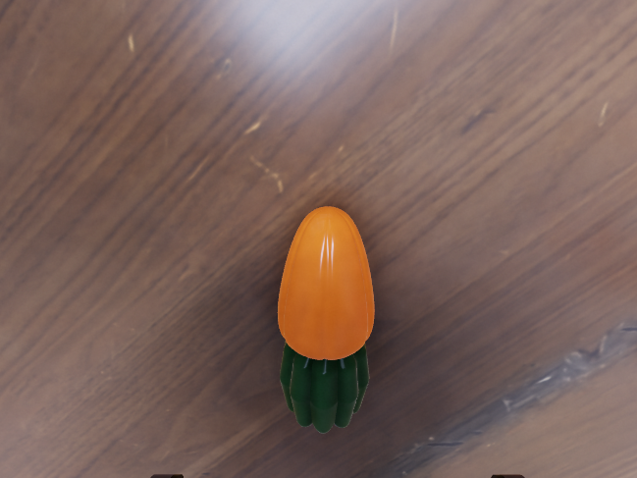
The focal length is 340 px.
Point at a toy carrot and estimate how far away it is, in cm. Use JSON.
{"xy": [323, 293], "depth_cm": 11.8}
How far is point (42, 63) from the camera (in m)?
0.129
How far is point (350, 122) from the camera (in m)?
0.135
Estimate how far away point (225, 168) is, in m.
0.142
